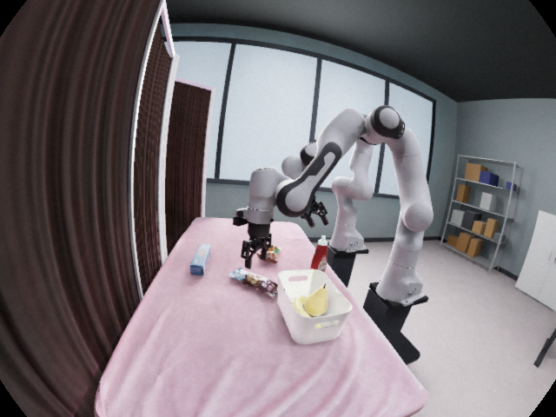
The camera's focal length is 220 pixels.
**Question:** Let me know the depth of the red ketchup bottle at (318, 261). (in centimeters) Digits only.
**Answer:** 87.0

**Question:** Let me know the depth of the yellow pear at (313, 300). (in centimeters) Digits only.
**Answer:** 62.6

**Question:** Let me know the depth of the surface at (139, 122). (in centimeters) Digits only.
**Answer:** 60.7

